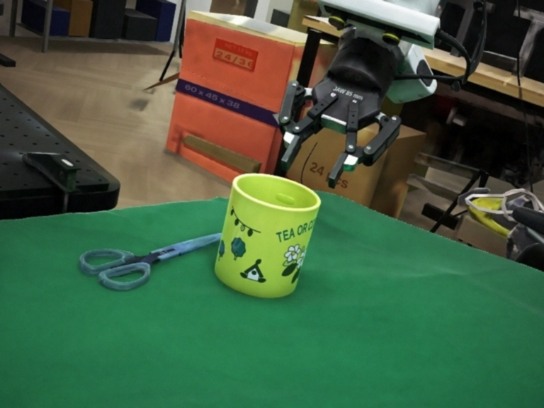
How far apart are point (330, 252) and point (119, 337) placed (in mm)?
304

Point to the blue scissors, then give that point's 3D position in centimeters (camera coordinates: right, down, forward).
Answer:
[143,264], at (-12.0, 5.7, 60.8)

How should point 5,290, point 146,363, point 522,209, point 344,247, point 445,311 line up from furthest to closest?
point 522,209
point 344,247
point 445,311
point 5,290
point 146,363

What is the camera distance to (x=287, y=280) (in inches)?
24.33

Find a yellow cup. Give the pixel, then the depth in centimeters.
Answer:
(260, 244), 59.2 centimeters

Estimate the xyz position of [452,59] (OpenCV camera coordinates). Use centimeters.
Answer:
(68.1, -54.7, 245.8)

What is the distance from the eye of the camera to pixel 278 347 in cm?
54.5

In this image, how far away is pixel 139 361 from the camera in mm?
487

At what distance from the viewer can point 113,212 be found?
0.713 metres

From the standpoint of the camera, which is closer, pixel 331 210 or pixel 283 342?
pixel 283 342

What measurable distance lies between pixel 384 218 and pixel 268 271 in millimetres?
322

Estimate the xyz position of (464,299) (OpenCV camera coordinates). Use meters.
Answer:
(0.199, 0.098, 0.673)

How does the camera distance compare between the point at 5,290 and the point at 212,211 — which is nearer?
the point at 5,290

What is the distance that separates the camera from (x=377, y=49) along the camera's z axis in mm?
737

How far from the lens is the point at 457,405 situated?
0.521 m

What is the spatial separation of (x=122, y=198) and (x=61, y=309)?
2.063 metres

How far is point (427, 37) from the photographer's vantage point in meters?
0.673

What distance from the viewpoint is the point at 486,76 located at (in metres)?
2.244

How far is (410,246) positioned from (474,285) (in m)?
0.112
